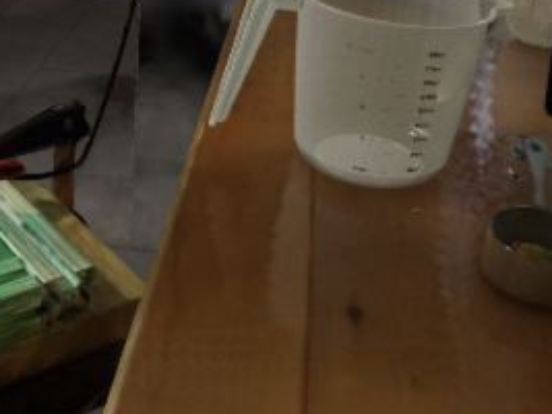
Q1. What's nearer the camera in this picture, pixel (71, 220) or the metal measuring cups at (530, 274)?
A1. The metal measuring cups at (530, 274)

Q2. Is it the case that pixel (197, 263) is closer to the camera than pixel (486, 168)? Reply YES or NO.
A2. YES

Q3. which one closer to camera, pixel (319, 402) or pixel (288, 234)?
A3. Pixel (319, 402)

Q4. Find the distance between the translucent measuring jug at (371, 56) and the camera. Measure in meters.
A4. About 0.522 meters

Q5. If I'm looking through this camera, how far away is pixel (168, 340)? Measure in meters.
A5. About 0.435 meters

